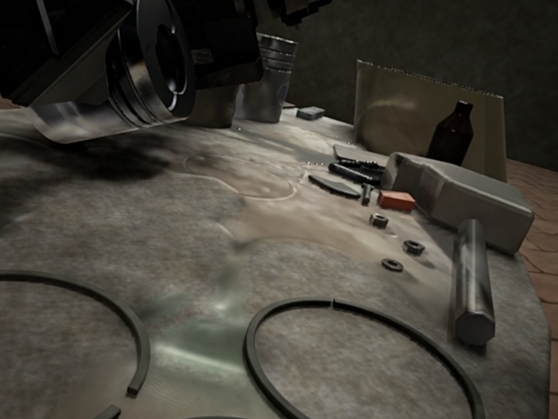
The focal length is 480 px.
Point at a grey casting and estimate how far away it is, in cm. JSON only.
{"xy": [469, 192], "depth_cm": 44.2}
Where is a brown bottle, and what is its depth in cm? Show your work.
Position in the image: (445, 138)
Edge pixels: (436, 126), (472, 139)
Span in the image = √((472 - 436)² + (139 - 126)²) = 38 px
Actual span ≈ 4.8 cm
Distance from the camera = focal length · actual span / span in the image = 480 · 4.8 / 38 = 60.6 cm
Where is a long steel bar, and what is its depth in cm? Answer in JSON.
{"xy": [469, 317], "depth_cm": 26.2}
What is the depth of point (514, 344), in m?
0.283
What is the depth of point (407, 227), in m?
0.438
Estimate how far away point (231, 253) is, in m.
0.309
